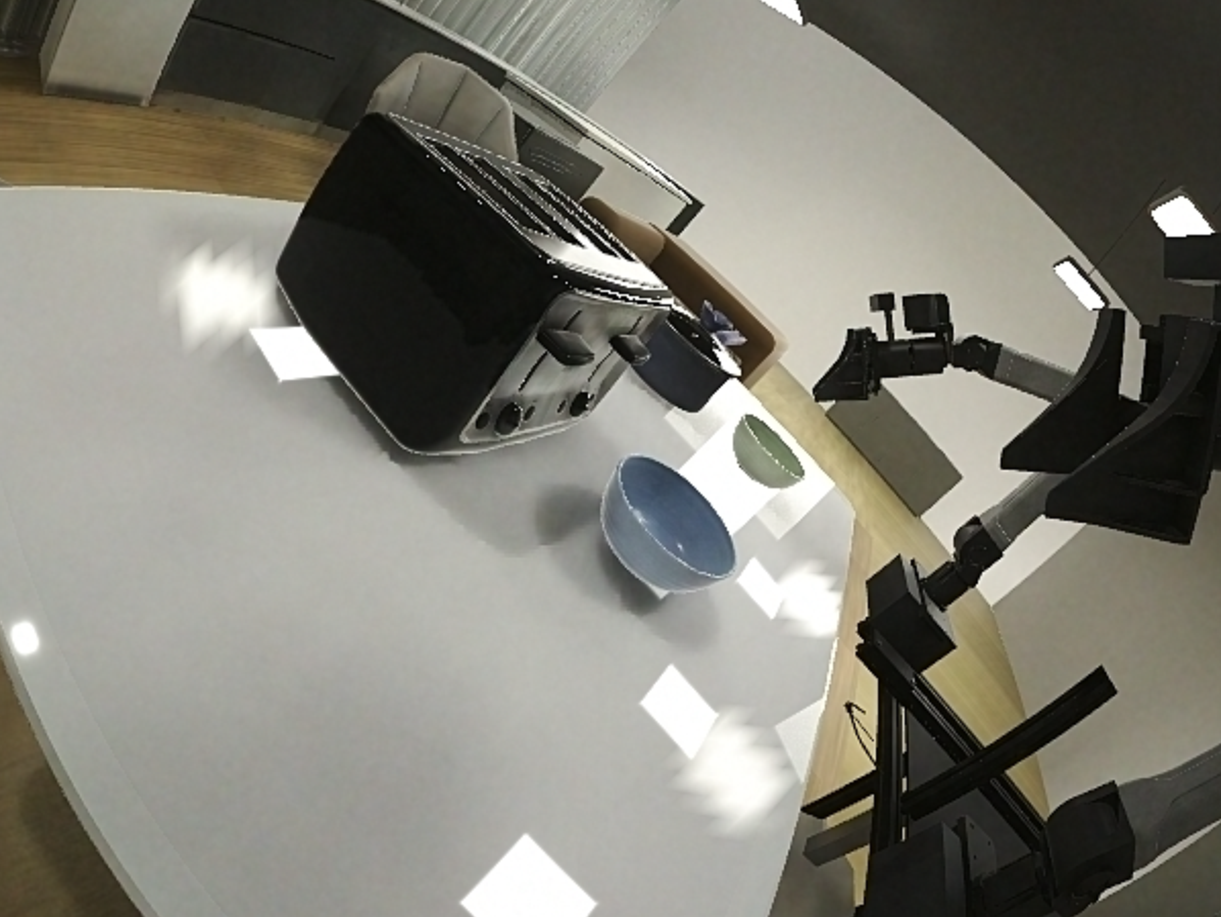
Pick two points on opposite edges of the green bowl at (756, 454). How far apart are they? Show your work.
Physical span ≈ 11.6 cm
Edges: (735, 428), (793, 485)
Span in pixels = √((793 - 735)² + (485 - 428)²) = 81 px
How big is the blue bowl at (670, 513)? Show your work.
Physical span ≈ 11.7 cm
Edges: (610, 477), (716, 582)
Span in pixels = √((716 - 610)² + (582 - 477)²) = 149 px
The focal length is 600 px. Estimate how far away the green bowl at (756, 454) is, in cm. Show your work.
Distance from the camera = focal length · physical span / span in pixels = 600 · 11.6 / 81 = 85.9 cm
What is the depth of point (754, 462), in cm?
79.8
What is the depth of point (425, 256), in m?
0.363
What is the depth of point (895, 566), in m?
0.901
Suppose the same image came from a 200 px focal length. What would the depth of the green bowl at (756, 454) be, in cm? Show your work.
Distance from the camera = focal length · physical span / span in pixels = 200 · 11.6 / 81 = 28.6 cm
